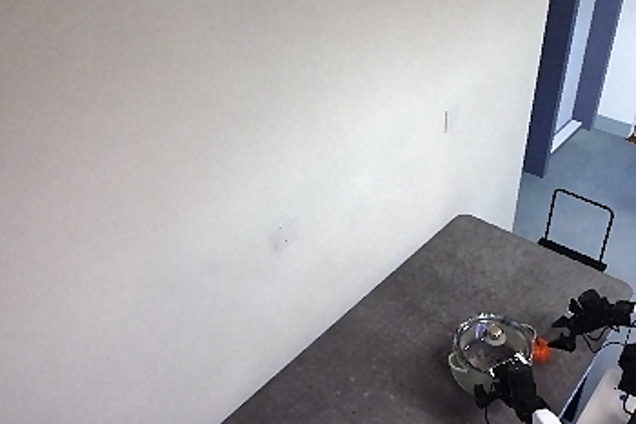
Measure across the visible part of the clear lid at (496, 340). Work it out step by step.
Actual size: about 23.2 cm
Edge pixels: (456, 349), (528, 333)
Size in pixels = sqrt((528 - 456)^2 + (349 - 333)^2) = 74 px
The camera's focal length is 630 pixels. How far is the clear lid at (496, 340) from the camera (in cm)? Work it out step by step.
Distance from the camera = focal length * actual size / size in pixels = 630 * 23.2 / 74 = 197.5 cm
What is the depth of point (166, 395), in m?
1.57
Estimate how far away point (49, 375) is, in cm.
126.2
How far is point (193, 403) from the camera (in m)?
1.67
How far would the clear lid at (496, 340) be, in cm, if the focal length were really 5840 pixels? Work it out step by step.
Distance from the camera = focal length * actual size / size in pixels = 5840 * 23.2 / 74 = 1830.9 cm
